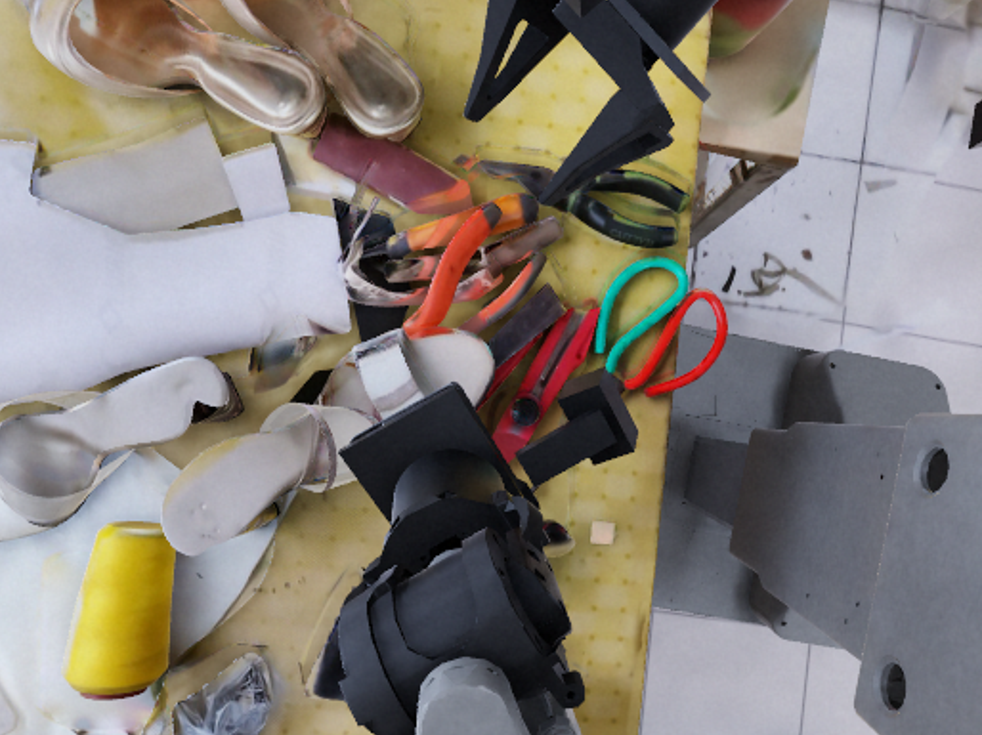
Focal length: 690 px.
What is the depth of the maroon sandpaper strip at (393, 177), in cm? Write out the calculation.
Real span ~ 4.5 cm
Opposite edges: (384, 196), (408, 147)
Span in pixels = sqrt((408 - 384)**2 + (196 - 147)**2) = 55 px
Distance = focal length * real span / span in pixels = 690 * 4.5 / 55 = 56.5 cm
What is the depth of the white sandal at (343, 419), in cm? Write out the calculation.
Real span ~ 27.3 cm
Opposite edges: (162, 524), (481, 339)
Span in pixels = sqrt((481 - 162)**2 + (524 - 339)**2) = 369 px
Distance = focal length * real span / span in pixels = 690 * 27.3 / 369 = 51.0 cm
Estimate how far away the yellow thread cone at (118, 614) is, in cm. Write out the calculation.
Real span ~ 13.3 cm
Opposite edges: (111, 700), (127, 521)
Span in pixels = sqrt((127 - 111)**2 + (700 - 521)**2) = 180 px
Distance = focal length * real span / span in pixels = 690 * 13.3 / 180 = 51.0 cm
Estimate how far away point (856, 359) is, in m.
1.131
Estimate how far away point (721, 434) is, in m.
1.229
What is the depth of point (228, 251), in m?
0.547
